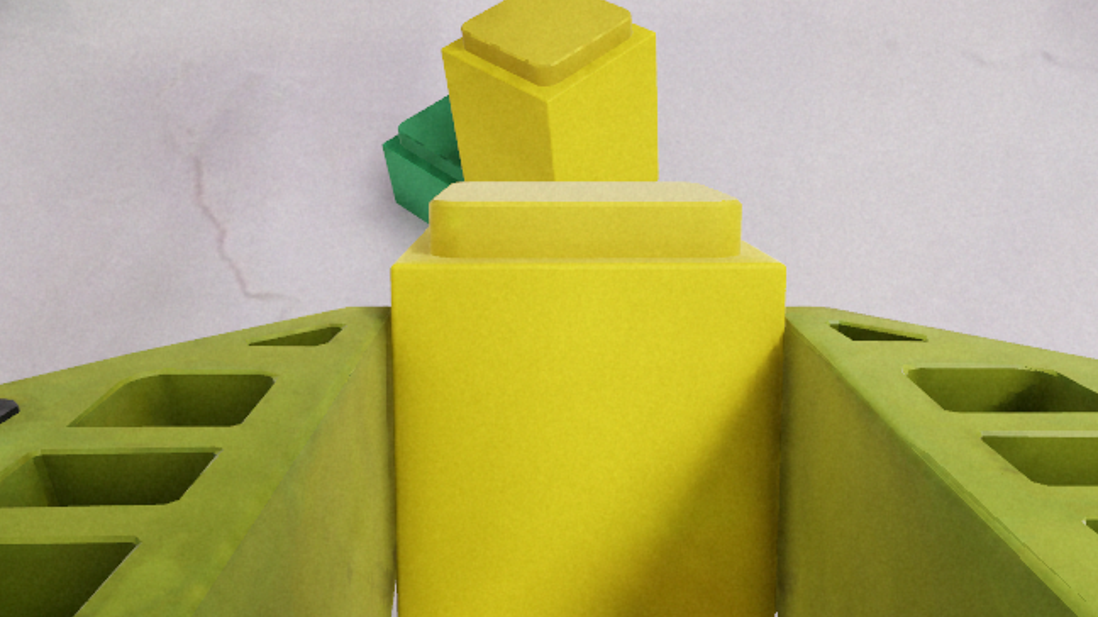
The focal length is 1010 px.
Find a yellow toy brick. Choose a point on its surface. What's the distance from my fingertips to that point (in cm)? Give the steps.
Where the fingertips would meet: at (581, 351), depth ≈ 9.6 cm
Yellow toy brick: at (561, 451), depth ≈ 8.3 cm
Forward = object depth − fingertip depth = 8.3 − 9.6 = -1.3 cm
Right of the fingertips ≈ -0.2 cm
Down from the fingertips ≈ 0.7 cm
Straight-line distance = √(forward² + right² + down²) = √((-1.3)² + (-0.2)² + 0.7²) = 1.5 cm
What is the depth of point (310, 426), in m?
0.060
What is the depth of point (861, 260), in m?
0.236
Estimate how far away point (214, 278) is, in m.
0.252
